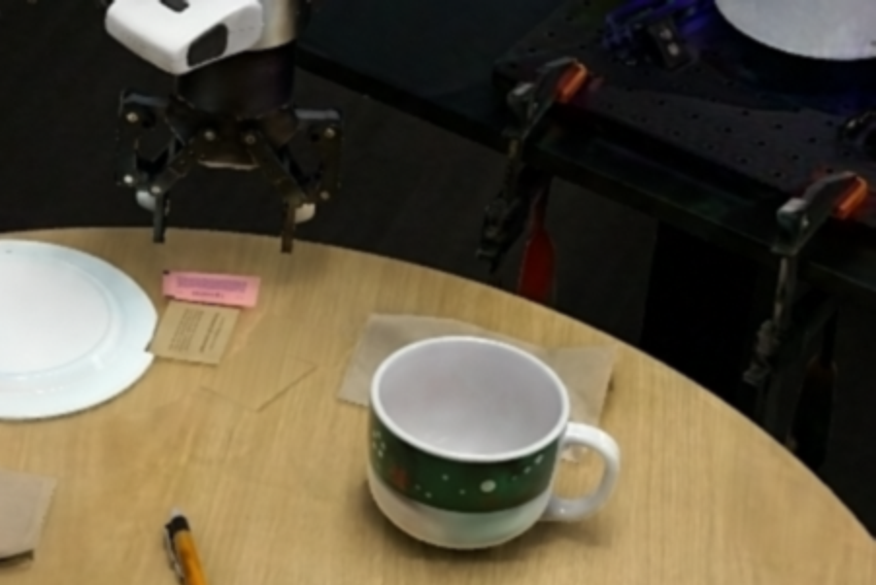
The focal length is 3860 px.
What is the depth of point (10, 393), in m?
2.394
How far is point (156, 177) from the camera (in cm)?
245.3
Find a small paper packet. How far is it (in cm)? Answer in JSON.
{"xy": [177, 327], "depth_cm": 247.0}
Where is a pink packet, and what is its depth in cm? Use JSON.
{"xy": [193, 290], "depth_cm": 250.1}
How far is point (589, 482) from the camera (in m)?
2.386
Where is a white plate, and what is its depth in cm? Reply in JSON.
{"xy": [82, 317], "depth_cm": 245.3}
